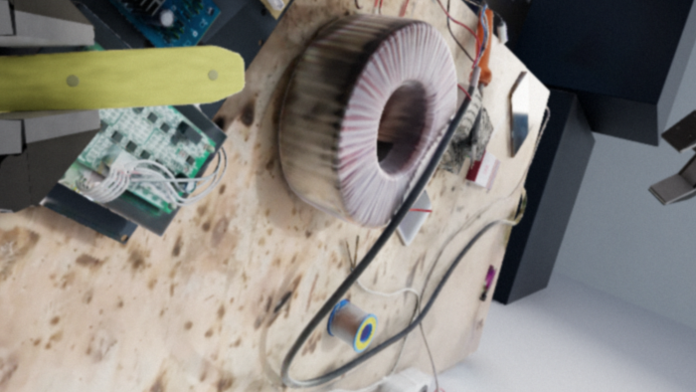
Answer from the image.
How much reach is still needed along the approach axis to get level with the toroidal transformer at column 386, row 72? 276 mm.
remaining end effector advance to the dark grey cable at column 309, row 325? 305 mm.
Which way and how far, horizontally and vertically, to line the fingers up with the toroidal transformer at column 386, row 72? Right by 124 mm and up by 4 mm.
